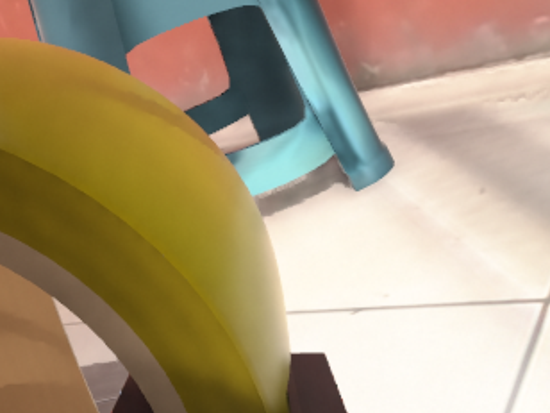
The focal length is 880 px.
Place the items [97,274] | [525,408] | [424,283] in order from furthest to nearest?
[424,283]
[525,408]
[97,274]

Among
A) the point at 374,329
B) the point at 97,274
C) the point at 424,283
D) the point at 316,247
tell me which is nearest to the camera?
the point at 97,274

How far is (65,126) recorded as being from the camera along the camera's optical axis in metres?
0.10

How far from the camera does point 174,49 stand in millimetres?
1307

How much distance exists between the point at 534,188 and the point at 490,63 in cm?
44.8

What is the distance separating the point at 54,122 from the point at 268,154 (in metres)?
0.71

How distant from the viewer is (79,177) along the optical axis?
0.291 feet

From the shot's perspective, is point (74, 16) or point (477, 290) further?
point (74, 16)

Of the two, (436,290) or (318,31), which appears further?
(318,31)

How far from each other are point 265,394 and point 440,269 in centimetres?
54.0

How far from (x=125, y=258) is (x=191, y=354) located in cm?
1.3

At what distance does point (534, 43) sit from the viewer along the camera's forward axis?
1085mm

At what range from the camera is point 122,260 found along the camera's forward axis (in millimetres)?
90

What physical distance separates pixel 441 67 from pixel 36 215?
1.10 m

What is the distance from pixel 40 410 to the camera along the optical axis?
27.4 cm

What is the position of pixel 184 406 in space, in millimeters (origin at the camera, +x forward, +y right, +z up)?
(95, -10, -22)

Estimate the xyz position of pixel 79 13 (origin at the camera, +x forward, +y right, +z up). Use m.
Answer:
(0.752, -0.168, 0.166)

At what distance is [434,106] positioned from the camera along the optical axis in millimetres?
1022

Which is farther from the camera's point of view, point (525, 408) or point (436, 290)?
point (436, 290)

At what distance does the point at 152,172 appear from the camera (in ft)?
0.34

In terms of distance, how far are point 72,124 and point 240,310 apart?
0.093 feet

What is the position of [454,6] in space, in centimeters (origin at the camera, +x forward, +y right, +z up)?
(110.5, 22.2, 24.8)

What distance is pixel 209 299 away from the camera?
0.09m
